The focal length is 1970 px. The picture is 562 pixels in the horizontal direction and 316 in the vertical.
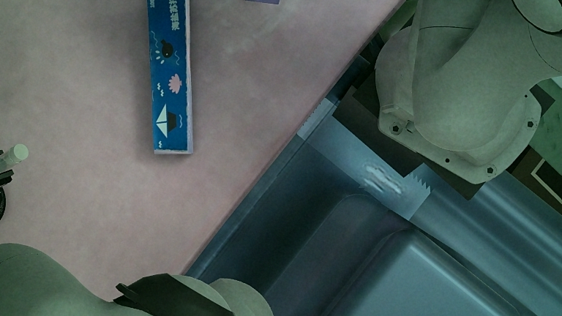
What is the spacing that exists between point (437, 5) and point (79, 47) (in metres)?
0.568

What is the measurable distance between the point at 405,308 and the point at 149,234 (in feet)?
1.119

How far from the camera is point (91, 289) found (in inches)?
99.10

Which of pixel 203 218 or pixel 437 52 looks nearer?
pixel 437 52

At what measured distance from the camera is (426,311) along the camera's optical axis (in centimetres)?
250.7

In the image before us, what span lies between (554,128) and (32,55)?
32.95 inches

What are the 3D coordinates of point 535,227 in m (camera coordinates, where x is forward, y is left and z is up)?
(2.893, -0.373, -0.103)

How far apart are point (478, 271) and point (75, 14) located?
2.060 ft

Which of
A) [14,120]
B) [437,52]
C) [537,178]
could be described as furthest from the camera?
[537,178]

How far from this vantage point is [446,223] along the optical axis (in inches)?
114.47

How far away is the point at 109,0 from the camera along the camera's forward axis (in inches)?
100.59

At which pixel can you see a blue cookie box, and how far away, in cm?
[171,83], 249.5 cm

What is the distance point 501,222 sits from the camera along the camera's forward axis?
2.896 metres

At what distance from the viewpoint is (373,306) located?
250.4cm

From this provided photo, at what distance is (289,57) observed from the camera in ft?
8.400

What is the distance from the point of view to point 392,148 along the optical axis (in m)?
2.747

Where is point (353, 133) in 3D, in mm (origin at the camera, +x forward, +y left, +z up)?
(2883, -107, 36)

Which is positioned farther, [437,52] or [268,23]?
[268,23]
